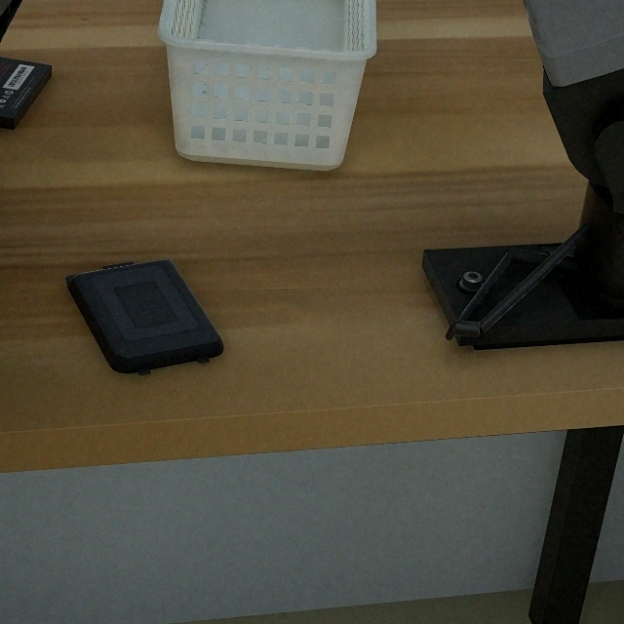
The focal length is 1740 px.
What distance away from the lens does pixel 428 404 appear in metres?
0.860

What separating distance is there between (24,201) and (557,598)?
92.3cm

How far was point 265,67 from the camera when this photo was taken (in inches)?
44.56

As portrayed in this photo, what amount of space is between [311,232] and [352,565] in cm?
83.4

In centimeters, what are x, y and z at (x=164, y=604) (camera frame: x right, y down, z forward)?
(-14.7, 29.0, 173.0)

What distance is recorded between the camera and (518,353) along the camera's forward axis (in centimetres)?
89.9

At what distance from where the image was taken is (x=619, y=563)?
1837 mm

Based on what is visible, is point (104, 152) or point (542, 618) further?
point (542, 618)

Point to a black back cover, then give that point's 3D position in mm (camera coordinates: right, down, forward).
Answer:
(151, 313), at (-81, 1, 885)

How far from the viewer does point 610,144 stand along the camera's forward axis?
839 mm

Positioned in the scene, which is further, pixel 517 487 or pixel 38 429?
pixel 517 487

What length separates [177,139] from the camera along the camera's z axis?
1.021 meters

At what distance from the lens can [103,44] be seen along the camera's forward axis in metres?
1.144

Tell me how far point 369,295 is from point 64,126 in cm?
24.1

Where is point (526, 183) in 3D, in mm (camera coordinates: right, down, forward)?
(128, -76, 1040)

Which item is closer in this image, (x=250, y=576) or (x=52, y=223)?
(x=52, y=223)

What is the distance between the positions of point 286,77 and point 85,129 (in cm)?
14.5

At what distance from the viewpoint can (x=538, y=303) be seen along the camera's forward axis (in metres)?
0.908
